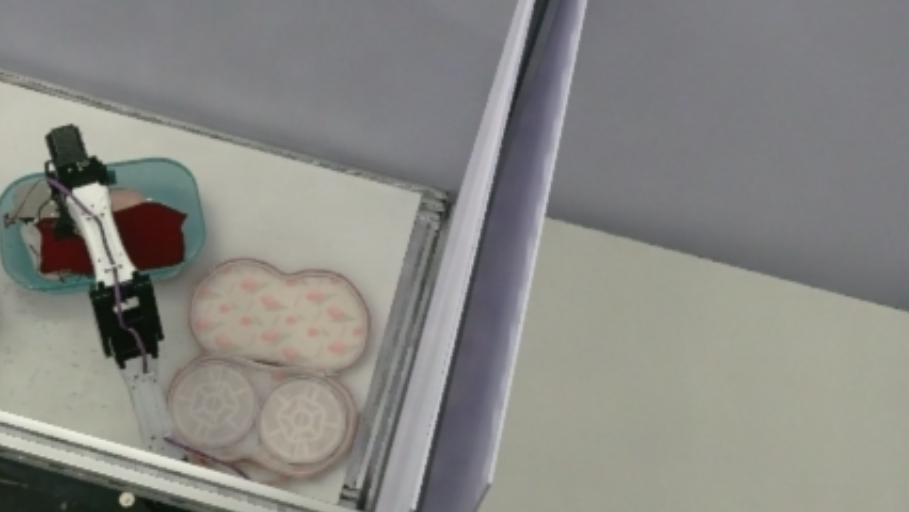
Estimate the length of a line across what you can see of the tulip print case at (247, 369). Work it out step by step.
Real size ≈ 27.5 cm
Endpoints: (188, 360), (343, 384)
Size in the image = √((343 − 188)² + (384 − 360)²) = 157 px
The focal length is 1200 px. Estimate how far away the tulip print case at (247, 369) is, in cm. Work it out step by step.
Depth = focal length × real size ÷ size in the image = 1200 × 27.5 ÷ 157 = 210.2 cm
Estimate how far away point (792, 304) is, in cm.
227.0
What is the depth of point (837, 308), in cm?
227.3
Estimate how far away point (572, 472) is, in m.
2.05
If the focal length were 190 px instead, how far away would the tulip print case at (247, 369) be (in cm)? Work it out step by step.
Depth = focal length × real size ÷ size in the image = 190 × 27.5 ÷ 157 = 33.3 cm
